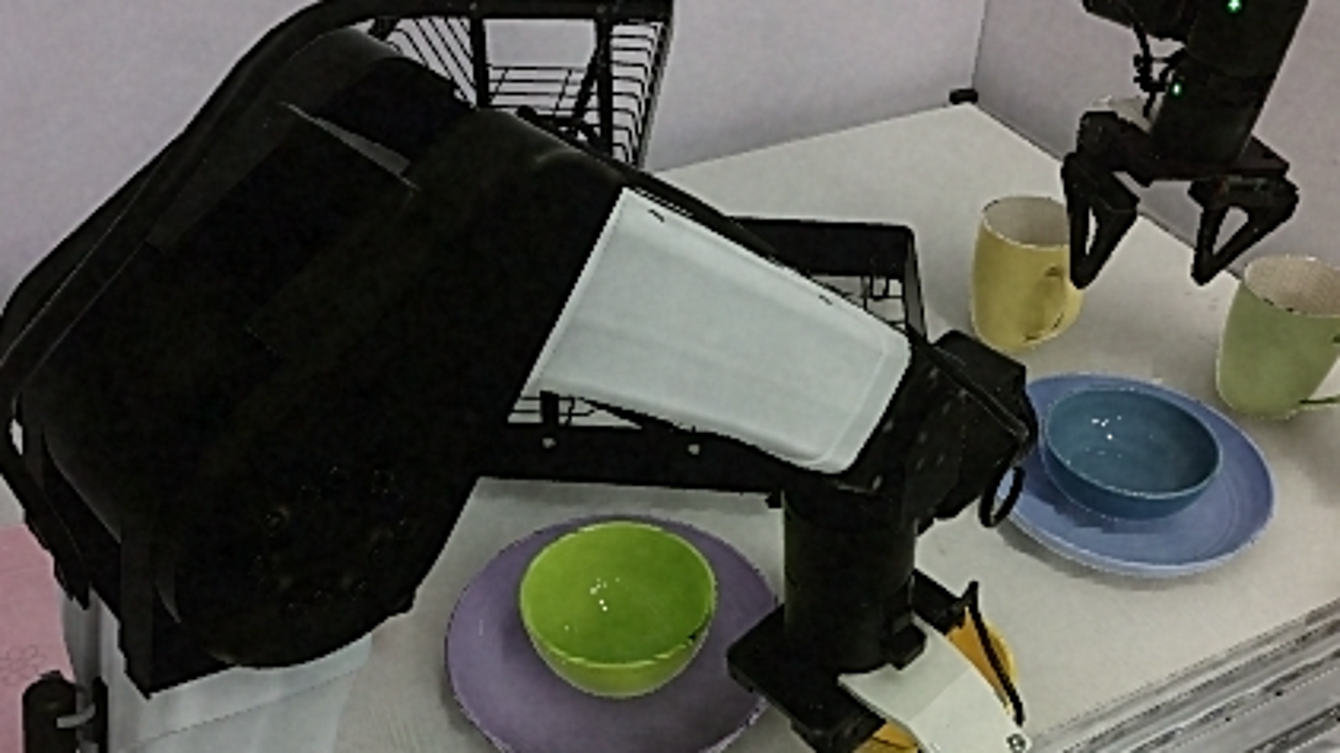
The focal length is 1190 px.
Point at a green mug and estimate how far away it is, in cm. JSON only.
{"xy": [1297, 354], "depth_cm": 84.1}
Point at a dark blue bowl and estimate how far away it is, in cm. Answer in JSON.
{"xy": [1084, 443], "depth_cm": 85.3}
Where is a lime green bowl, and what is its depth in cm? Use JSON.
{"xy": [643, 624], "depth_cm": 72.6}
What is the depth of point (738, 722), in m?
0.67
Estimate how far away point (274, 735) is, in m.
0.28
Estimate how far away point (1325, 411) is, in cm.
90.4
